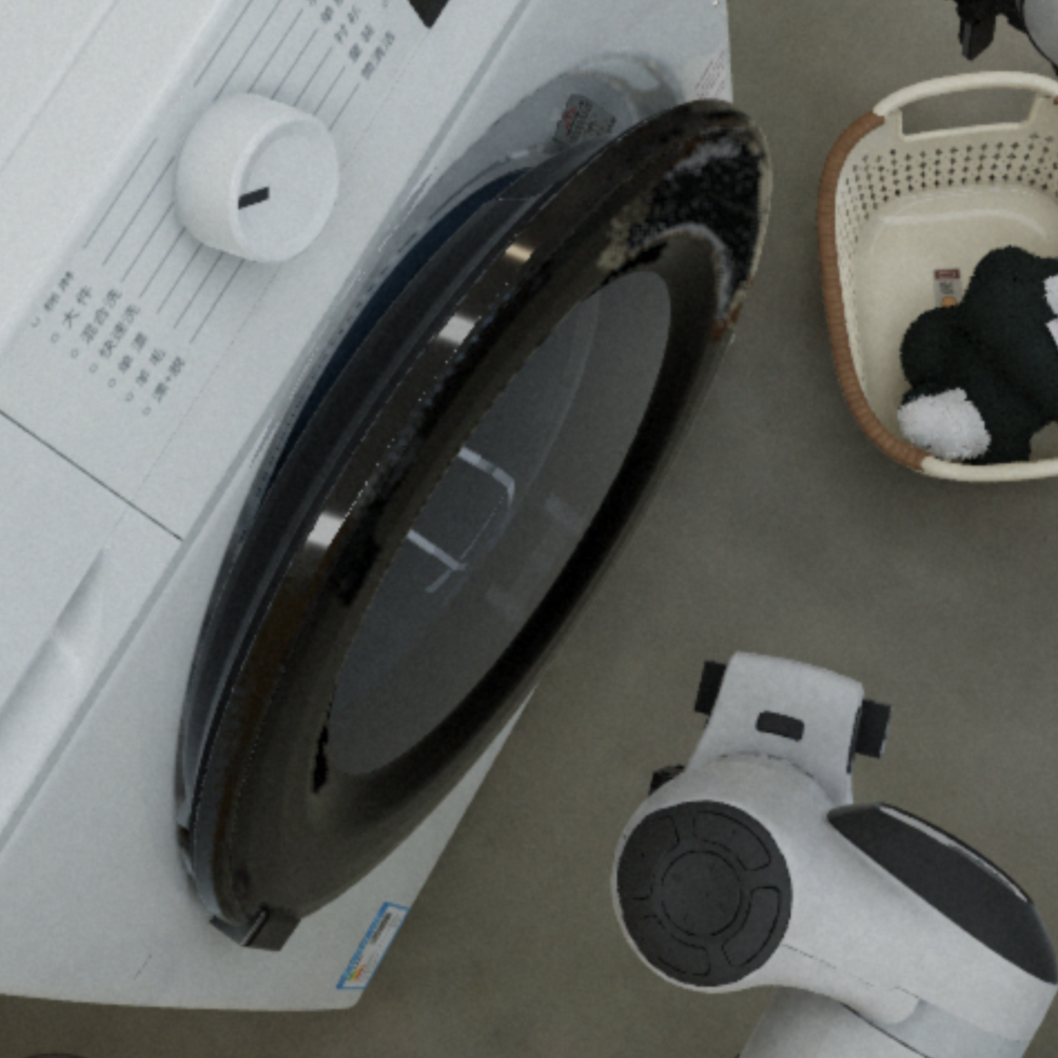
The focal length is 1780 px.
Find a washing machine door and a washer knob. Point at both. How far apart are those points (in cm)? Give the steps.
Washing machine door: at (493, 435), depth ≈ 79.3 cm
Washer knob: at (257, 165), depth ≈ 57.7 cm
Offset across the image ≈ 10.8 cm
Depth offset = 79.3 - 57.7 = 21.6 cm
Distance = √(offset across the image² + depth offset²) = √(10.8² + 21.6²) = 24.1 cm
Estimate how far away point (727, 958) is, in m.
0.668
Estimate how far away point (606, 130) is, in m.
0.903
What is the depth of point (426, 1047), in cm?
125.8
